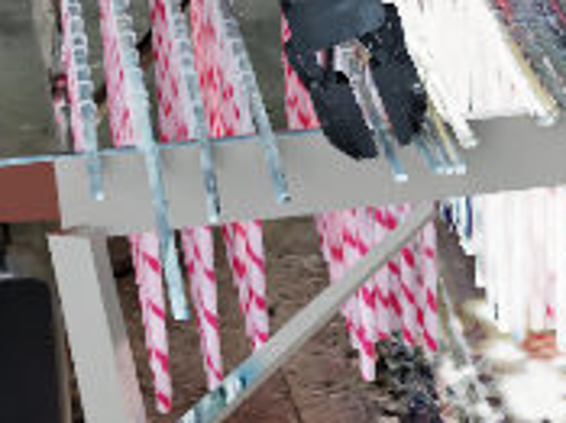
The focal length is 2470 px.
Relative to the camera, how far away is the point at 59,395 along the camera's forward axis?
2.655 meters

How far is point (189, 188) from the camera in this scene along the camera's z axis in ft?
7.277

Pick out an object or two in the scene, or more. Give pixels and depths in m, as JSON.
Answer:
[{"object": "grey rod", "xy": [215, 82], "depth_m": 2.622}]

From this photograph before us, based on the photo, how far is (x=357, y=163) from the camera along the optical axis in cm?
222.8

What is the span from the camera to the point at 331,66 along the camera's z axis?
6.837 feet

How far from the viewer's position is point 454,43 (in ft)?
8.500

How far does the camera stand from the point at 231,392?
2246 millimetres

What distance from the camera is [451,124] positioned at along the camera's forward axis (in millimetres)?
2224

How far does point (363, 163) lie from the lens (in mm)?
2229
